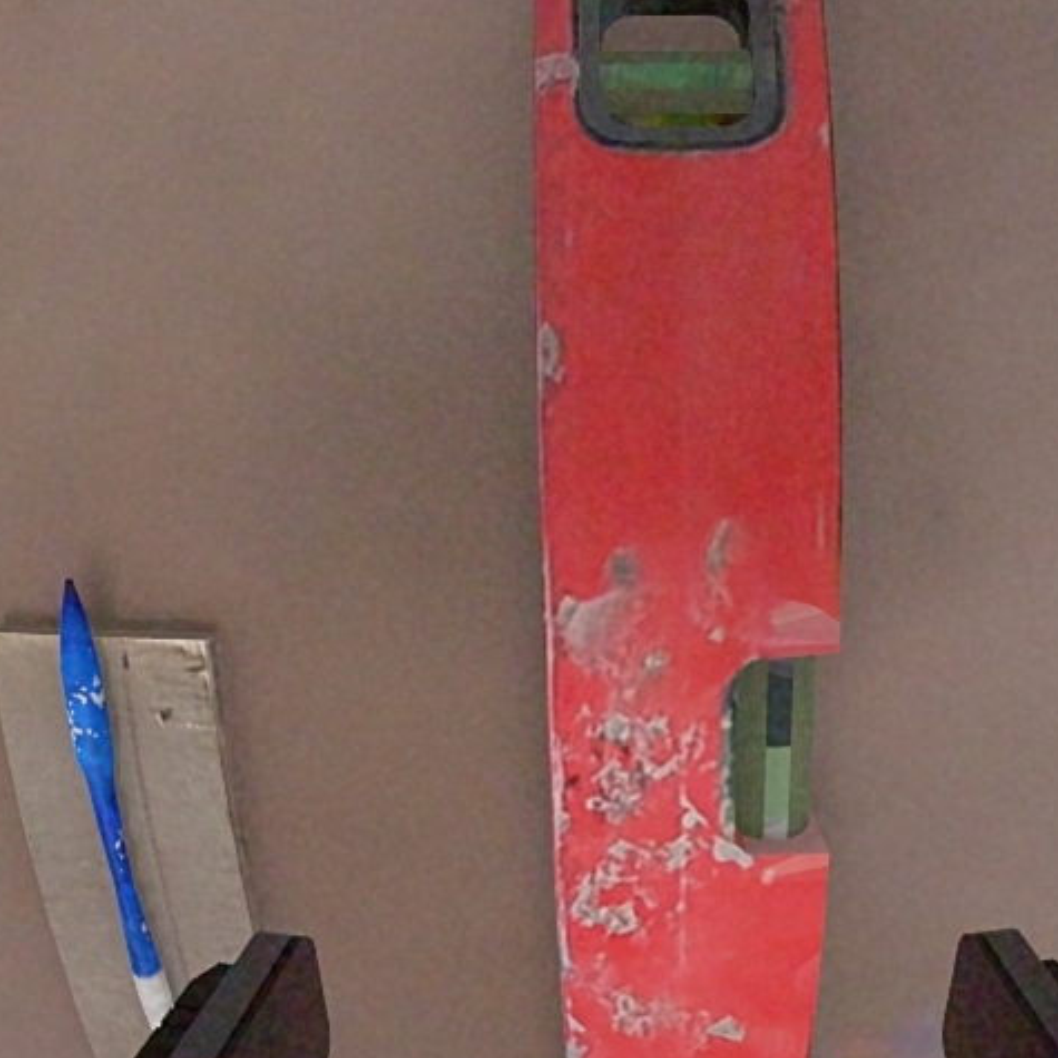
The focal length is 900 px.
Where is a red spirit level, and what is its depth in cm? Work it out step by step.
Position in the image: (696, 1056)
Edge pixels: (541, 550), (841, 547)
Size in the image = √((841 − 541)² + (550 − 547)²) = 300 px
Physical size ≈ 5.9 cm
Depth = focal length × physical size ÷ size in the image = 900 × 5.9 ÷ 300 = 17.7 cm
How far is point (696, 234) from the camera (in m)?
0.168
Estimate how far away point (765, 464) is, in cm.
17.3
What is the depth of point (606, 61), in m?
0.169
